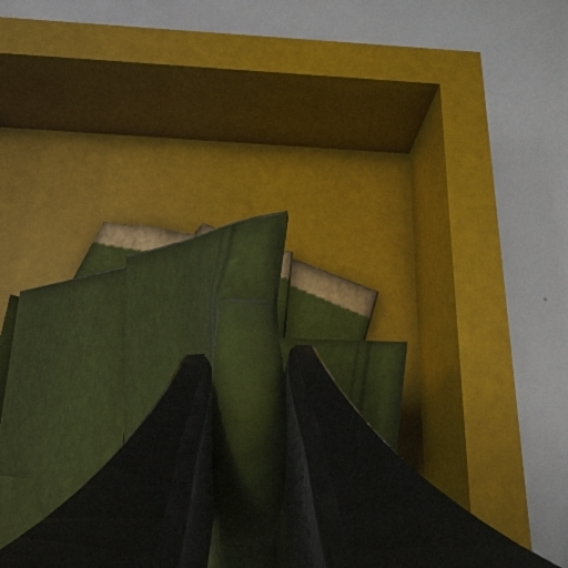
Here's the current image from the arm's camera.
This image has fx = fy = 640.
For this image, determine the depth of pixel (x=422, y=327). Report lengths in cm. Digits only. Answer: 32.1
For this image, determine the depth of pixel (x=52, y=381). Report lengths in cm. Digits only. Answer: 21.7
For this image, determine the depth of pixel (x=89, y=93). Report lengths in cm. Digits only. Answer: 32.9
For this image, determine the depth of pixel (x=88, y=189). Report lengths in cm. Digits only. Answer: 34.7
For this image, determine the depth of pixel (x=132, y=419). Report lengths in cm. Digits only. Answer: 18.0
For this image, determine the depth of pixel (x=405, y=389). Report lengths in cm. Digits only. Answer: 31.7
